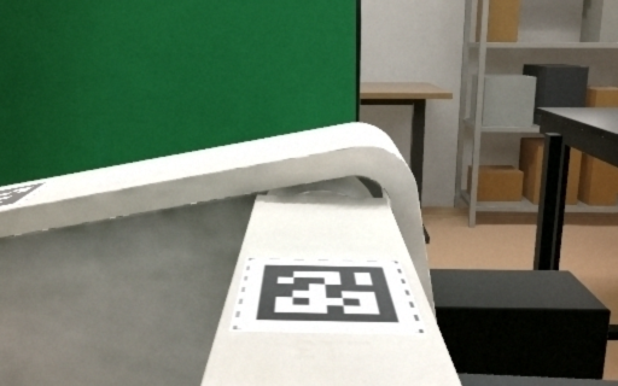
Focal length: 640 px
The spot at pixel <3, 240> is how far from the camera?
~17.6 cm

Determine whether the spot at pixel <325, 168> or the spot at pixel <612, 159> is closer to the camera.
the spot at pixel <325, 168>

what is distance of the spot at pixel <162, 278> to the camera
~17.8 cm

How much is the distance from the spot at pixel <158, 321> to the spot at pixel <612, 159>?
~163.5 cm

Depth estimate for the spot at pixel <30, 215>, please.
~14.8 cm

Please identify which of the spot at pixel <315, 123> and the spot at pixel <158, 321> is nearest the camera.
the spot at pixel <158, 321>

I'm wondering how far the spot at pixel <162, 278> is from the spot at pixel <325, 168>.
~6.4 cm

